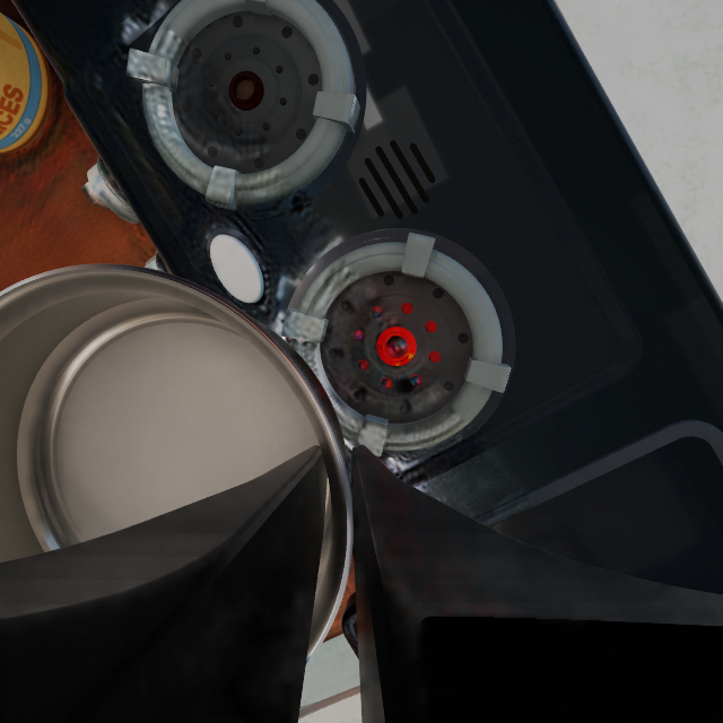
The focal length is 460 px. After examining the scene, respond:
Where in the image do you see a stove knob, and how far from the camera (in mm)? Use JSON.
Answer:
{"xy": [102, 199], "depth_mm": 200}

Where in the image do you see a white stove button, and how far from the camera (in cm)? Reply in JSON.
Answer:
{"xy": [244, 276], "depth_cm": 18.2}

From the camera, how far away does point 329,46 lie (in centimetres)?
16.2

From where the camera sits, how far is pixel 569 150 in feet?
0.527

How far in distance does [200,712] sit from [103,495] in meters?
0.111

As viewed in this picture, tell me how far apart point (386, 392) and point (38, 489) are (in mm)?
115

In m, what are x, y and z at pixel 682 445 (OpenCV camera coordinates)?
(0.135, 0.035, 0.191)

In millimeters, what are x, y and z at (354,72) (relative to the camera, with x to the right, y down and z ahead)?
(-3, -106, 168)

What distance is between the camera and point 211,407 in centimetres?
11.7

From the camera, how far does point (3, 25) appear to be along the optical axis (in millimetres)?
205

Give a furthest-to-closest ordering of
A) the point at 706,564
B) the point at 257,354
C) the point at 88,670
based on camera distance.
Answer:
the point at 706,564, the point at 257,354, the point at 88,670

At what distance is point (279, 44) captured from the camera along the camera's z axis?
0.170 m

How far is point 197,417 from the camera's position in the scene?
0.117 meters

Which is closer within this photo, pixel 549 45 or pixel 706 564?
pixel 549 45

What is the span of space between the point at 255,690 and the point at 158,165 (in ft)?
0.632

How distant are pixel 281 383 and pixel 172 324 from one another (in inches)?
1.26

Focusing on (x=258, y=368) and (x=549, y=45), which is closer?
(x=258, y=368)

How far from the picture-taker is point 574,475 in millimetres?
174

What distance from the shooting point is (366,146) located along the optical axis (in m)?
0.172
